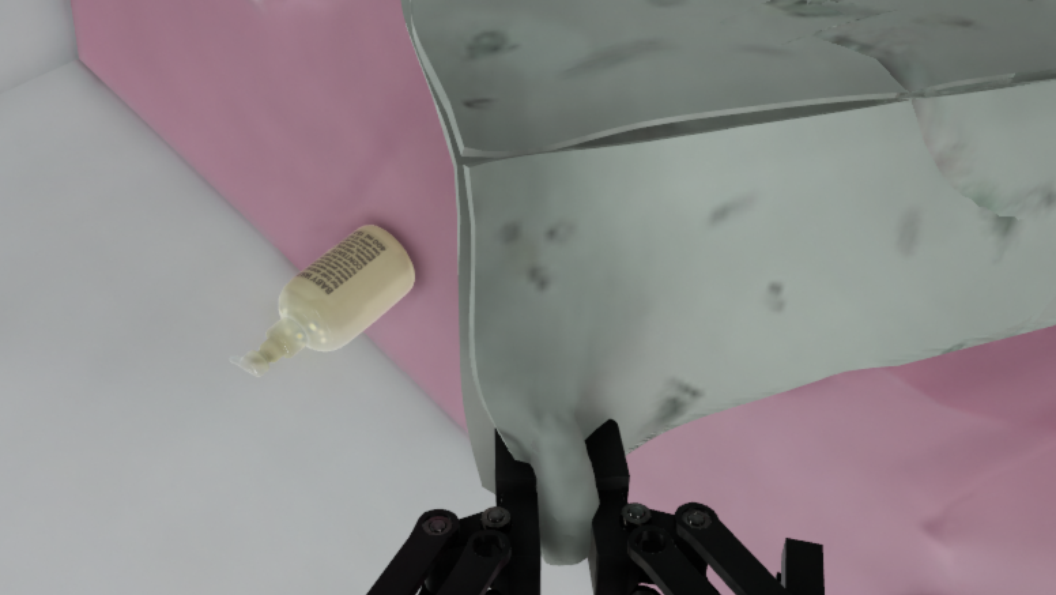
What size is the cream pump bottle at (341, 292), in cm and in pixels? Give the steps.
Actual span ≈ 11.8 cm
Edge pixels: (300, 326), (401, 245)
Apparent span = √((401 - 300)² + (326 - 245)²) = 129 px
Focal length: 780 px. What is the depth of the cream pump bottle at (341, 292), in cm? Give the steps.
Depth = focal length · actual span / apparent span = 780 · 11.8 / 129 = 71.3 cm
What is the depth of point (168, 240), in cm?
83.4
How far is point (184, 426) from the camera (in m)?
0.773
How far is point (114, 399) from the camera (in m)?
0.761
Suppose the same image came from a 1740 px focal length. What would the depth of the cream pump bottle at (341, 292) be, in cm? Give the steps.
Depth = focal length · actual span / apparent span = 1740 · 11.8 / 129 = 159.2 cm
